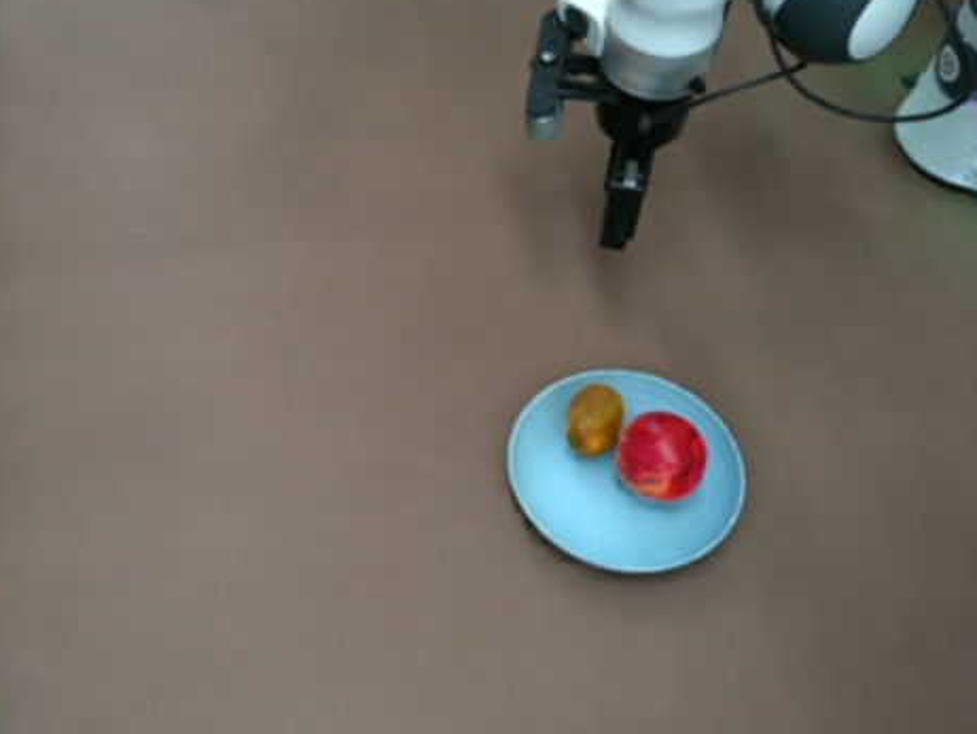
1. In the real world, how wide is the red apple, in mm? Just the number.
74
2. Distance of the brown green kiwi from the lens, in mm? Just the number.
1194
